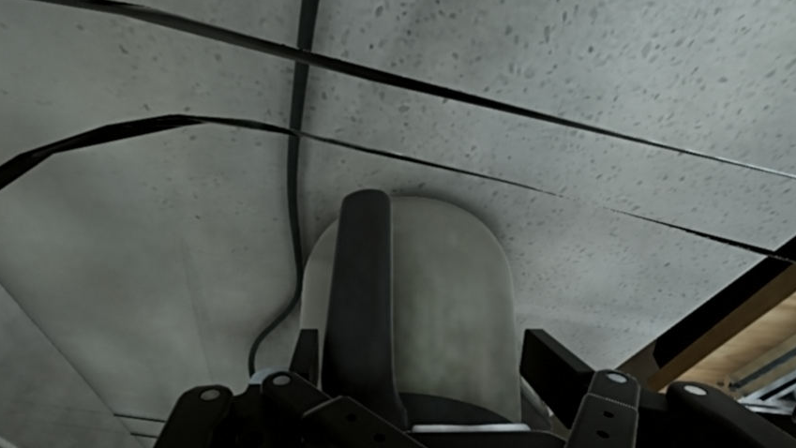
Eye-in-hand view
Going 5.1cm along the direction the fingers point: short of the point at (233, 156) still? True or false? True
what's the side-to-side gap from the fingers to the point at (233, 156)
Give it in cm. Should be 10cm to the left.
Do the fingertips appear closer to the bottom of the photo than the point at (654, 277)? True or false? True.
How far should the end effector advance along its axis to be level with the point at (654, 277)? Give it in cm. 12cm forward.
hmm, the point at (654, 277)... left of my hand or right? Looks like right.
